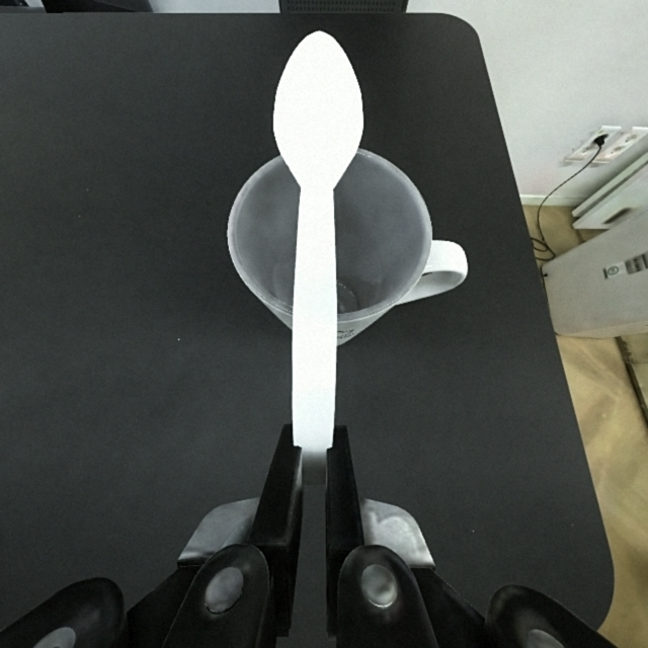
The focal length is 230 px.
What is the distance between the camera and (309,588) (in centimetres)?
16.8

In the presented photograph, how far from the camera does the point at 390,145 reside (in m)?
0.27

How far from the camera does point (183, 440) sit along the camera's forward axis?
0.627ft

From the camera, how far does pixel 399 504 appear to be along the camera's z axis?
0.592ft

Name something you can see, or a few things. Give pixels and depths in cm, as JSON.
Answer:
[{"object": "white plastic spoon", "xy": [329, 135], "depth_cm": 8.6}]

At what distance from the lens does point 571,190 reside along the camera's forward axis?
3.519 ft

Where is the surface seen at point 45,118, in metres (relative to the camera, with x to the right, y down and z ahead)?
(-0.337, -0.248, 0.275)

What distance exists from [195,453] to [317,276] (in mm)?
200

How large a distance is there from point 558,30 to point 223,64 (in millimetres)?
904

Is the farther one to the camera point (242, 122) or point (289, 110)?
point (242, 122)

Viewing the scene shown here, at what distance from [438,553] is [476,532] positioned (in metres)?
0.03

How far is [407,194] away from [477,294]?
0.17 metres

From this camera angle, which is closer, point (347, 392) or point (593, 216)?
point (347, 392)

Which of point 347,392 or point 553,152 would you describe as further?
point 553,152

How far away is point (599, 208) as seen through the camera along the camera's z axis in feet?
3.27

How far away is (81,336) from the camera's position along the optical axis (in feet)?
0.69

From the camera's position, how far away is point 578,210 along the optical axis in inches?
43.05

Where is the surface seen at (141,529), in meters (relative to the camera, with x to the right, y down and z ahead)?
(-0.141, 0.158, 0.176)
